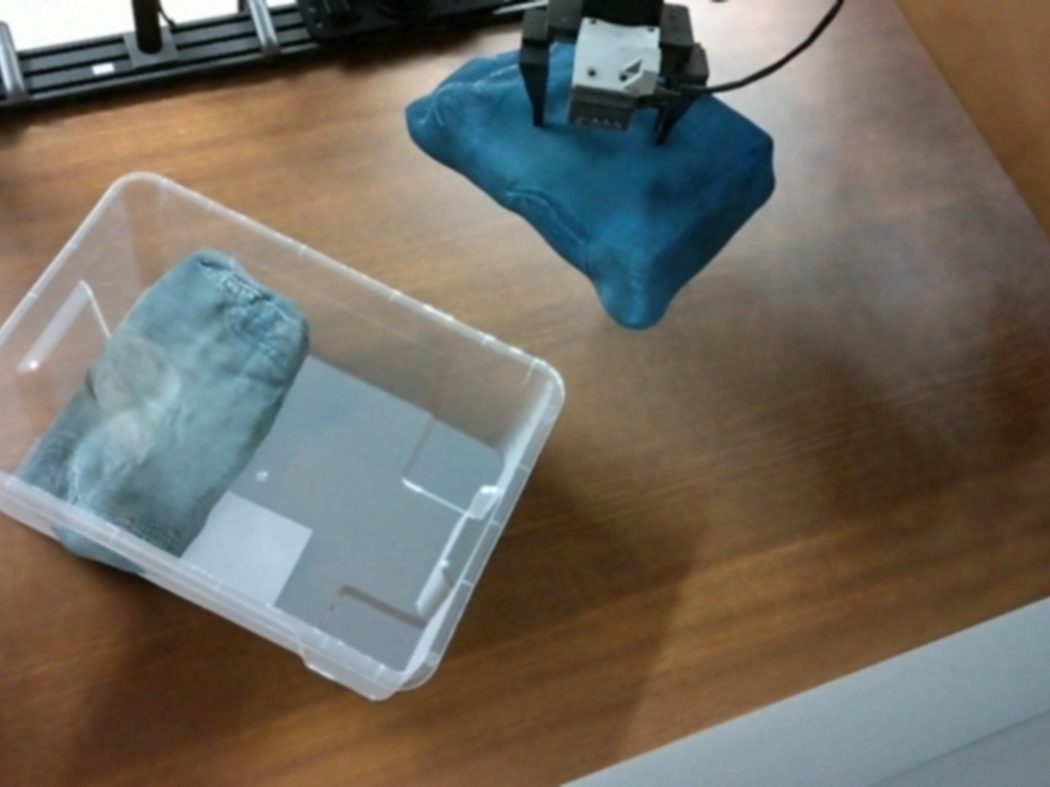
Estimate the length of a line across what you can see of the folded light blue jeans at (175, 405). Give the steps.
True span ≈ 14.6 cm
Edges: (99, 355), (252, 457)
Span in the image = √((252 − 99)² + (457 − 355)²) = 184 px
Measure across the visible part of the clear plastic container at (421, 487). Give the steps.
True span ≈ 38.9 cm
Edges: (16, 310), (492, 547)
Span in the image = √((492 − 16)² + (547 − 310)²) = 532 px
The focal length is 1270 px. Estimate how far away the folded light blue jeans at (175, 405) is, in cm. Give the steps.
Depth = focal length × true span ÷ span in the image = 1270 × 14.6 ÷ 184 = 100.8 cm
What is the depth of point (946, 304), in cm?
122.5
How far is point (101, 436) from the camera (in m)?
0.957
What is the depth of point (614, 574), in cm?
104.7
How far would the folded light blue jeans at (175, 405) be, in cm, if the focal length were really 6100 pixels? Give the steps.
Depth = focal length × true span ÷ span in the image = 6100 × 14.6 ÷ 184 = 484.0 cm
